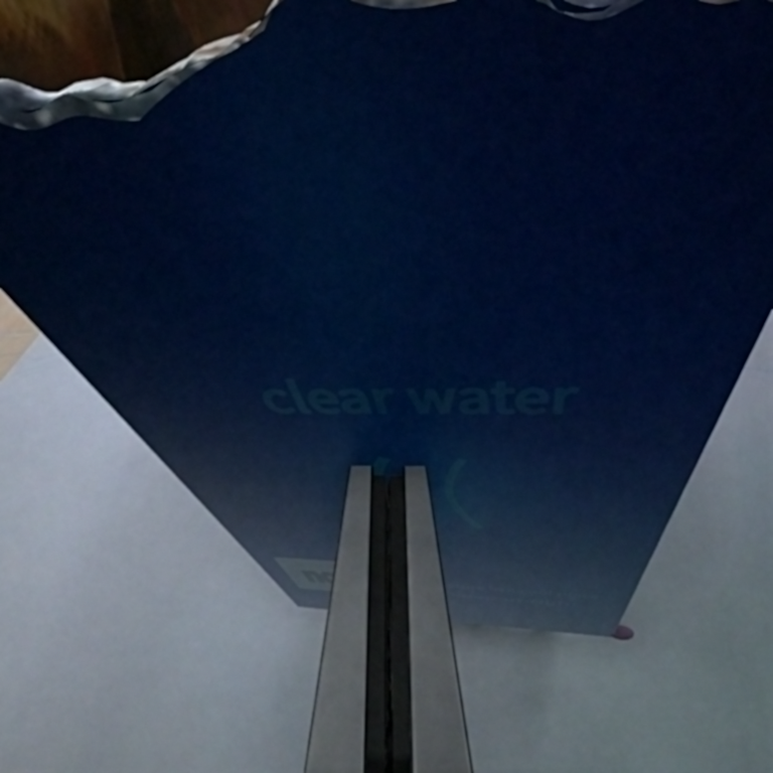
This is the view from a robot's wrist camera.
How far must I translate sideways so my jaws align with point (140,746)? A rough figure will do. 3 inches left
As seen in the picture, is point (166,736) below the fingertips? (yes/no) yes
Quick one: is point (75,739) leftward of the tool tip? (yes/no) yes
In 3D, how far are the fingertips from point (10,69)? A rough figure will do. 3 inches
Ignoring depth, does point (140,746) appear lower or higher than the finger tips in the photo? lower
